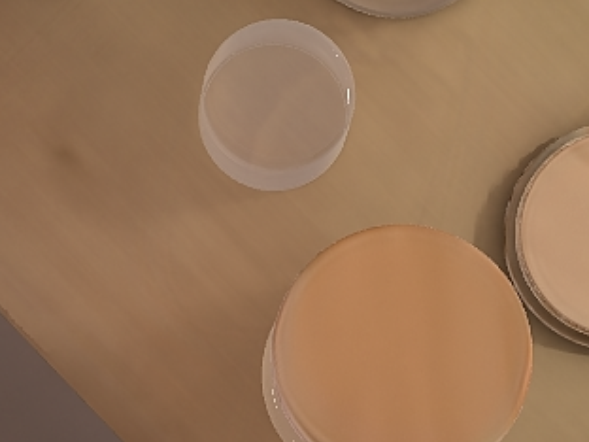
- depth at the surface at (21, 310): 1.27 metres
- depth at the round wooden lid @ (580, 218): 1.26 metres
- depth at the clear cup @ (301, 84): 1.22 metres
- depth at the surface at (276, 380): 1.11 metres
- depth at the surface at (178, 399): 1.27 metres
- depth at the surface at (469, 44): 1.29 metres
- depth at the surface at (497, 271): 1.12 metres
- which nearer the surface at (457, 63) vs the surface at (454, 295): the surface at (454, 295)
